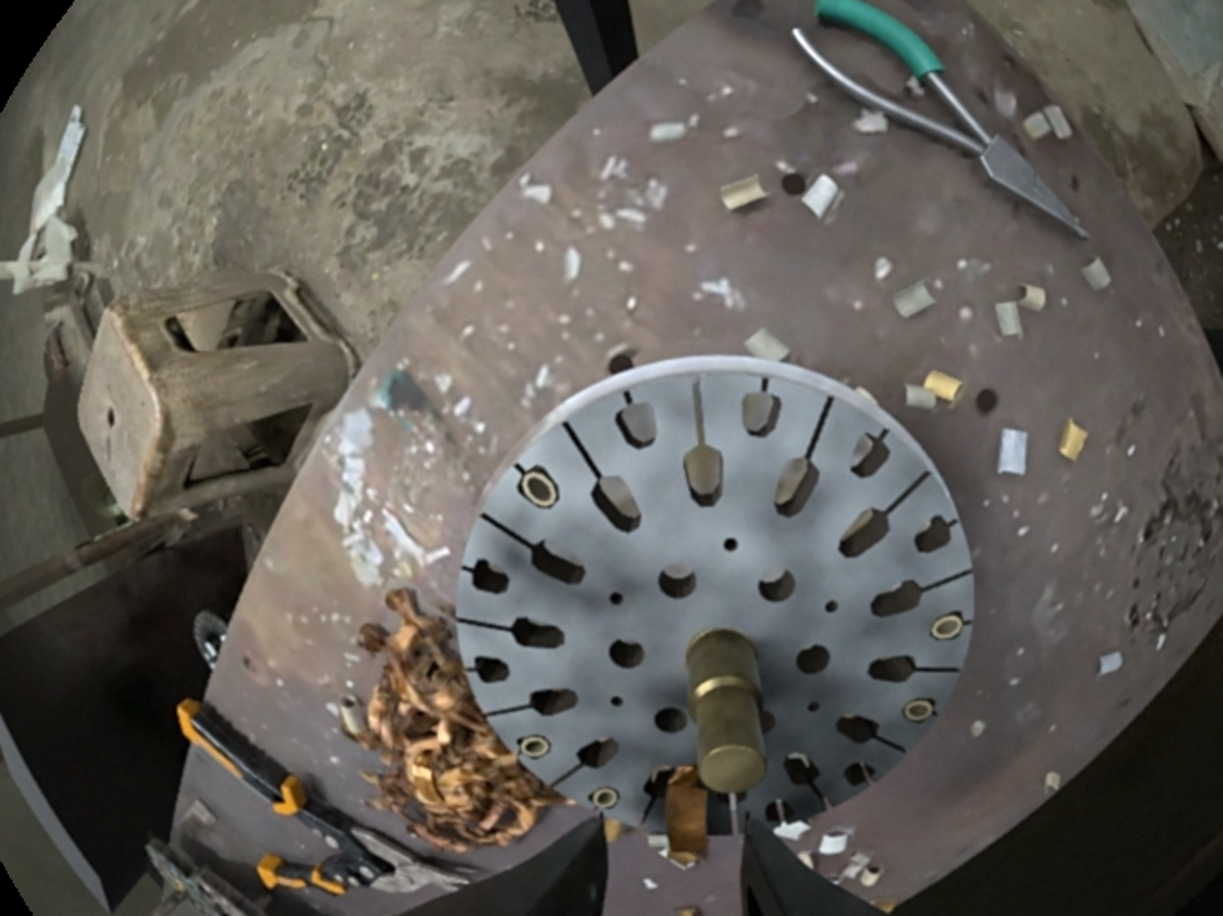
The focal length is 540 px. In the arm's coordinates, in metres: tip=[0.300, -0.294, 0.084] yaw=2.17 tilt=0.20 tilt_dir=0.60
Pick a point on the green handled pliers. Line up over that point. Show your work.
Green handled pliers: at (1027, 184)
Going straight down, the gripper lands at: (674, 820)
Offset right in the image ≈ 0.141 m
Offset up in the image ≈ 0.191 m
Image right, in the arm's axes = (cos(yaw), sin(yaw)) = (cos(2.17), sin(2.17)) = (-0.564, 0.826)
Image up, in the arm's axes = (-sin(yaw), cos(yaw)) = (-0.826, -0.564)
Move = offset right × image right + offset up × image up = 0.141 × (-0.564, 0.826) + 0.191 × (-0.826, -0.564) = (-0.237, 0.009) m
Goal = tip + move = (0.300, -0.294) + (-0.237, 0.009) = (0.063, -0.285) m
Distance to move = √((-0.237)² + 0.009²) = 0.237 m
Lined up before the move (within 0.02 m)? 0.237 ≥ 0.02, so no
